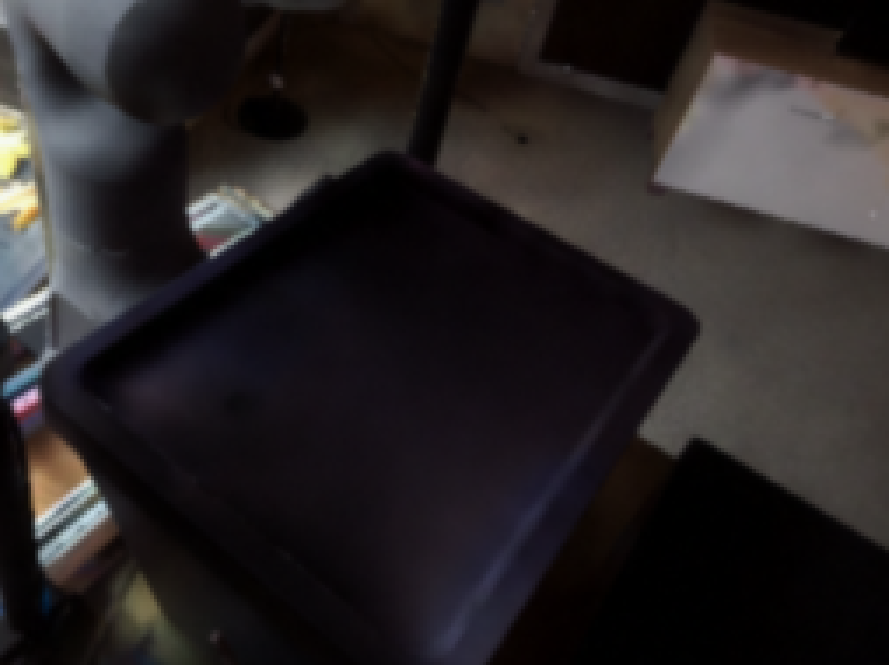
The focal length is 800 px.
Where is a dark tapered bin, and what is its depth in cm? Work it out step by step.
Location: (369, 383)
Opposite edges: (172, 283), (569, 536)
Apparent span = sqrt((569 - 172)^2 + (536 - 283)^2) = 471 px
Actual span ≈ 27.9 cm
Distance = focal length * actual span / apparent span = 800 * 27.9 / 471 = 47.4 cm
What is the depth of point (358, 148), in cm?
237.9
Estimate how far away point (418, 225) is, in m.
0.61
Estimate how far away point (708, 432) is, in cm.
176.7
